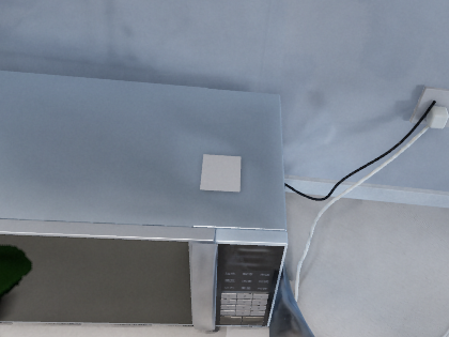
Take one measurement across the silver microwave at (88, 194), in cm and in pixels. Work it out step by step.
Physical size ≈ 41.1 cm
Edges: (84, 324), (93, 78)
Apparent size = √((93 - 84)² + (324 - 78)²) = 246 px
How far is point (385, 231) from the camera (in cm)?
106.6
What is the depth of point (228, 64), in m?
0.848
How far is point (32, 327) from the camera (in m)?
0.807
